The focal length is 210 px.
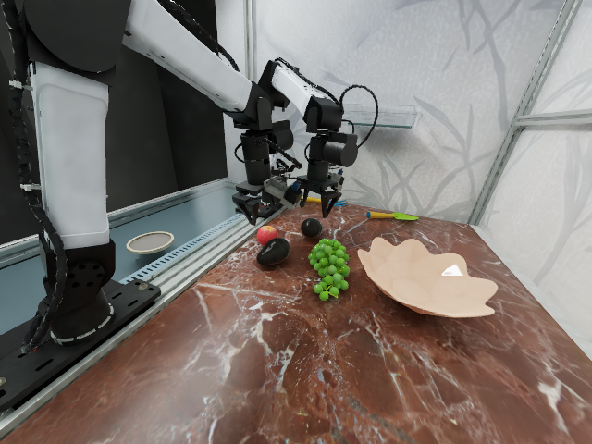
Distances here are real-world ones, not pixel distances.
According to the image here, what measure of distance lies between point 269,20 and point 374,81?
50.7 centimetres

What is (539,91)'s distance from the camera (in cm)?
66.3

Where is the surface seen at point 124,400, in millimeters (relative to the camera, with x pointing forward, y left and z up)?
(260, 209, -218)

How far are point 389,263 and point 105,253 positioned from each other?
54.1 centimetres

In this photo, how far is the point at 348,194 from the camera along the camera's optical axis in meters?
1.04

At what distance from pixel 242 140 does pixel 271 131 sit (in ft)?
0.22

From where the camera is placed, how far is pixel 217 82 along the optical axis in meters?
0.34

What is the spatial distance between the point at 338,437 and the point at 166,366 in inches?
9.40

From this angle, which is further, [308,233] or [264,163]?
[308,233]

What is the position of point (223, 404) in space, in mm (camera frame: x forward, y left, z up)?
(263, 89, -225)

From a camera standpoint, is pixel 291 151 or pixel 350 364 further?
pixel 291 151

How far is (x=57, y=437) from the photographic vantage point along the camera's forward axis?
8.95 inches

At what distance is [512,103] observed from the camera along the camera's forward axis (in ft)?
2.37

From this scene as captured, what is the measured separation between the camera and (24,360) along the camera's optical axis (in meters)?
0.27

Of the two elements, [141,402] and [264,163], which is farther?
[264,163]

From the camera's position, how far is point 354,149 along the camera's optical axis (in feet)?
1.59

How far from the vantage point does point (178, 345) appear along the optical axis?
0.33 metres
